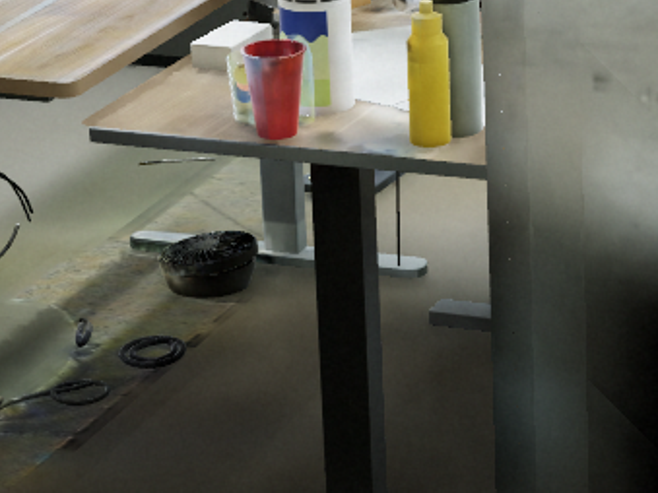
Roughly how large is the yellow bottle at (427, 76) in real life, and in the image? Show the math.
True size ≈ 21.4 cm
Edge pixels: (425, 0), (430, 147)
Size in the image = √((430 - 425)² + (147 - 0)²) = 147 px
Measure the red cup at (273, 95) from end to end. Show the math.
True size ≈ 15.2 cm
Edge pixels: (273, 38), (273, 139)
Size in the image = 139 - 38 = 101 px
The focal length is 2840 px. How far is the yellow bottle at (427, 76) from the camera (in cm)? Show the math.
Depth = focal length × true size / size in the image = 2840 × 21.4 / 147 = 413.4 cm
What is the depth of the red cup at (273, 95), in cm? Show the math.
Depth = focal length × true size / size in the image = 2840 × 15.2 / 101 = 427.4 cm
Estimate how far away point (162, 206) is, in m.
6.332
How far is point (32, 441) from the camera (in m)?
5.183
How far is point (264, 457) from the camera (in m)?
5.059
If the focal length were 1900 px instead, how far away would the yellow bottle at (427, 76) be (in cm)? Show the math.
Depth = focal length × true size / size in the image = 1900 × 21.4 / 147 = 276.6 cm
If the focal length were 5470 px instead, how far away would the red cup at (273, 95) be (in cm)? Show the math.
Depth = focal length × true size / size in the image = 5470 × 15.2 / 101 = 823.2 cm
